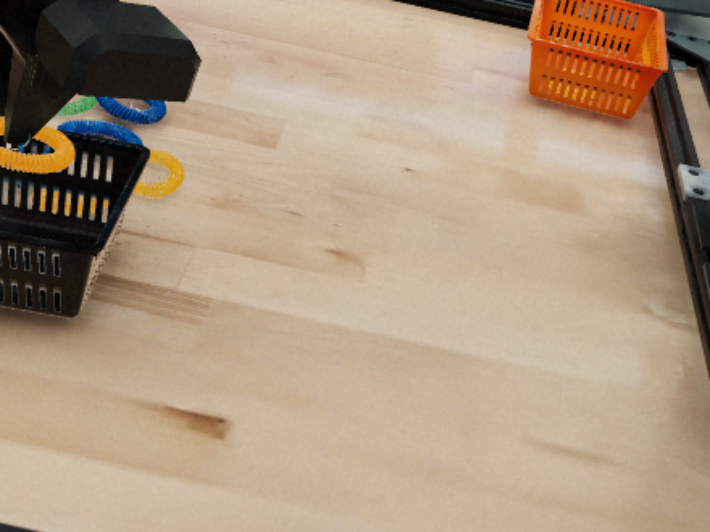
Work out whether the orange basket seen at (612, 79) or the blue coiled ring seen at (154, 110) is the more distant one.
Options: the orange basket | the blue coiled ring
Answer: the orange basket
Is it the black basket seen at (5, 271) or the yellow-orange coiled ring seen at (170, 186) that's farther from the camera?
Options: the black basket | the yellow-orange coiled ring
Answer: the yellow-orange coiled ring
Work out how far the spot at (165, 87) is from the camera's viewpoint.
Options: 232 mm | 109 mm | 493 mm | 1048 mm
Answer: 493 mm
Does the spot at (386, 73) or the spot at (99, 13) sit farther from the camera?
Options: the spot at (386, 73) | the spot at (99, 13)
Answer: the spot at (386, 73)
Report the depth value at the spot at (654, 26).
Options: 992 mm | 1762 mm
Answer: 992 mm
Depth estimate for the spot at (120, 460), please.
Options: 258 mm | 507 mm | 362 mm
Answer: 507 mm
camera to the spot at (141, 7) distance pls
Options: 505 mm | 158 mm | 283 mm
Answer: 505 mm
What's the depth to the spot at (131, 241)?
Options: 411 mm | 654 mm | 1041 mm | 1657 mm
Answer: 654 mm
